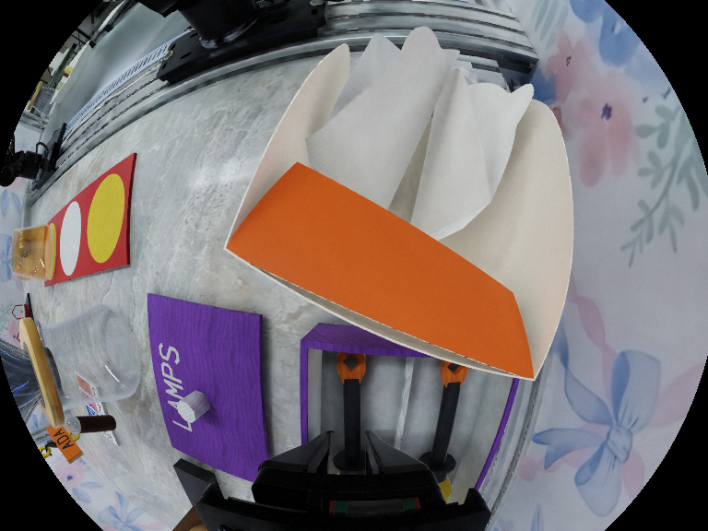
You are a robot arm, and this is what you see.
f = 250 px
Give me the depth of the mat at (97, 247). [inches]
=> Somewhere near 7.4 in.
Is the white coffee filter at (464, 154) less than 4.4 in out from the lens? Reply YES or NO.
=> YES
Is the separation between the lid at (201, 338) and the camera under 3 in? Reply YES or NO.
=> NO
How far back from the lens is the spot at pixel (489, 25)? [inches]
=> Close to 6.1 in.
Does the spot at pixel (147, 417) appear deeper in the image than the spot at pixel (402, 472)? Reply YES or NO.
=> YES
